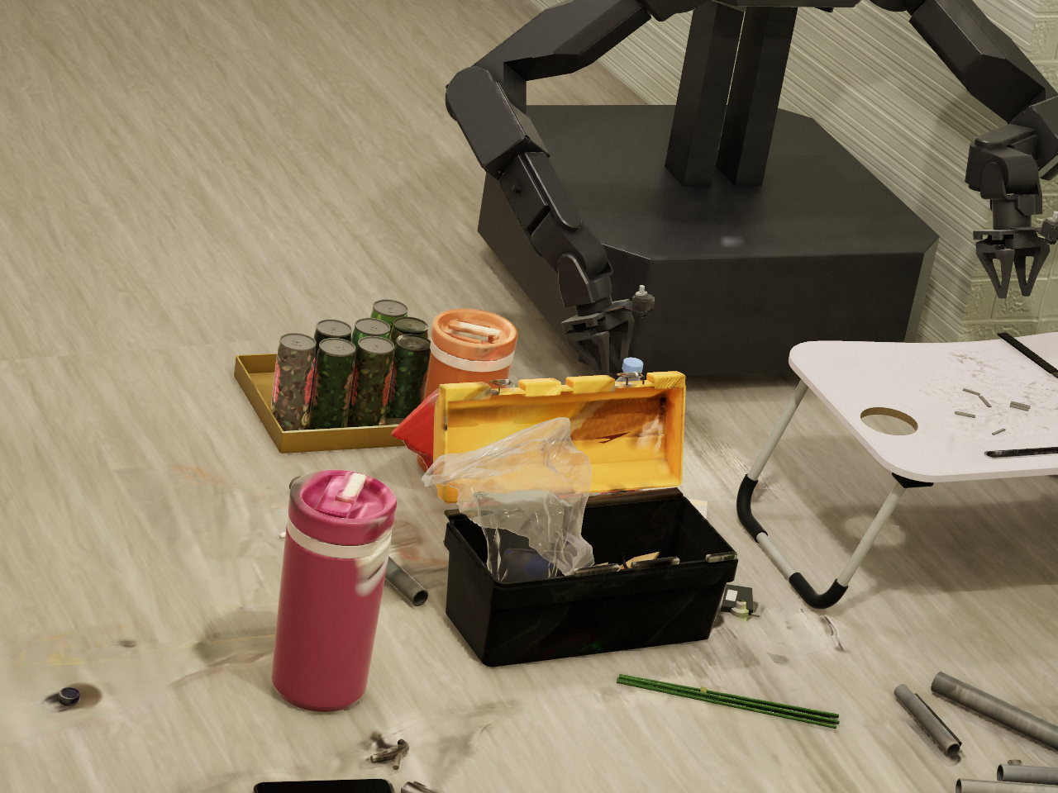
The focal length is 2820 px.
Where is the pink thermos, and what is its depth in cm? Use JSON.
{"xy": [310, 667], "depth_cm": 352.8}
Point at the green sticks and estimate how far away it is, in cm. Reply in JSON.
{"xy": [747, 701], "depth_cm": 371.8}
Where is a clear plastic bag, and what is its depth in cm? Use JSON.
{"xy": [536, 467], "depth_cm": 373.5}
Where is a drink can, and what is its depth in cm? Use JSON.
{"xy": [285, 390], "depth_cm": 415.4}
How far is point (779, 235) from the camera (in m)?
4.489
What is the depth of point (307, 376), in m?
4.152
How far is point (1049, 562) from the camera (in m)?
4.194
